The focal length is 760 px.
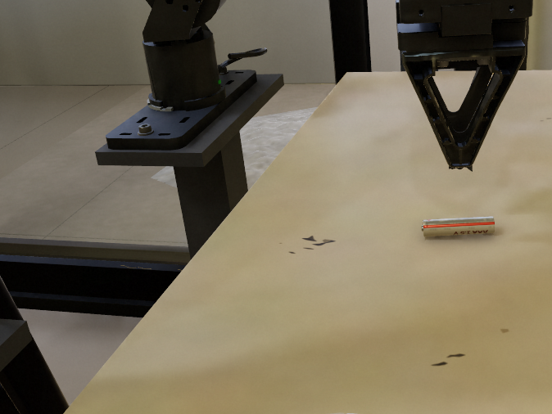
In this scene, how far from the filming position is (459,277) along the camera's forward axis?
1.378 feet

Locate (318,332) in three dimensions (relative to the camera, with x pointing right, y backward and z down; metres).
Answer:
(0.022, -0.389, 0.064)

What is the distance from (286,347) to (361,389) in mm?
51

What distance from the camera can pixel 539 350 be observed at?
352mm

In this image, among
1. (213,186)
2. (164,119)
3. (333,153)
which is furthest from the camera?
(213,186)

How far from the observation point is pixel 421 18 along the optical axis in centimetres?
36.4

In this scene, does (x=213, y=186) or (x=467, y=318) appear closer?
(x=467, y=318)

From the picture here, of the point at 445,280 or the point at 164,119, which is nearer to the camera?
the point at 445,280

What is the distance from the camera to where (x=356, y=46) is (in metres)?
0.97

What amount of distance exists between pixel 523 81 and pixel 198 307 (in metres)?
0.46

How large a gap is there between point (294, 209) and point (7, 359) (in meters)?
0.21

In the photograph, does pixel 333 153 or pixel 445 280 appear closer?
pixel 445 280

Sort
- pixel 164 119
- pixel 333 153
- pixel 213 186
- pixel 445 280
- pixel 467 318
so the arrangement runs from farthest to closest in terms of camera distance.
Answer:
pixel 213 186 → pixel 164 119 → pixel 333 153 → pixel 445 280 → pixel 467 318

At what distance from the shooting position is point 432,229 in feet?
1.51

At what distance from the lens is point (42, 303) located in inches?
51.67

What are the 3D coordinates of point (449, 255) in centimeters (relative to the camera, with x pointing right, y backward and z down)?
(10.2, -44.4, 2.9)

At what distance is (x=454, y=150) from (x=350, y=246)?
9.0cm

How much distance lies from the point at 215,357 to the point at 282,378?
4.0cm

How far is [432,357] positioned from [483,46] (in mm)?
157

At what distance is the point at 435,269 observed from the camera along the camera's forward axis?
43.1 cm

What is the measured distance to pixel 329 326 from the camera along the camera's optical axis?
39.2 centimetres

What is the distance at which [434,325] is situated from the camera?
38.2 centimetres

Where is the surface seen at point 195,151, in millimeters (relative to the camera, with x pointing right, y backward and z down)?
(-64, -617, -44)
